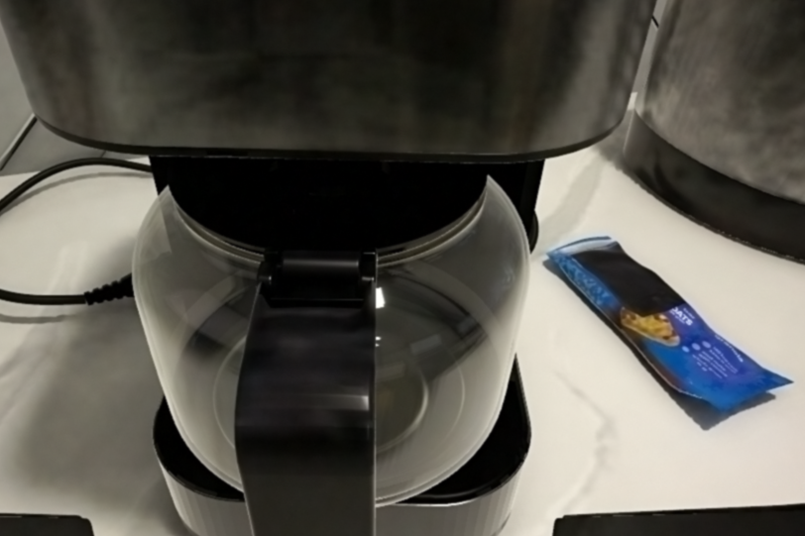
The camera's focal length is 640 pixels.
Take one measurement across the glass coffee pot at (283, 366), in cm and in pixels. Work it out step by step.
Physical size: about 10.3 cm
Edges: (165, 397), (502, 404)
Size in the image = sqrt((502 - 165)^2 + (404 - 397)^2) = 337 px
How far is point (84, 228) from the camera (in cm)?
41.3
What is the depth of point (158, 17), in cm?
11.2
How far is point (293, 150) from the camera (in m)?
0.129
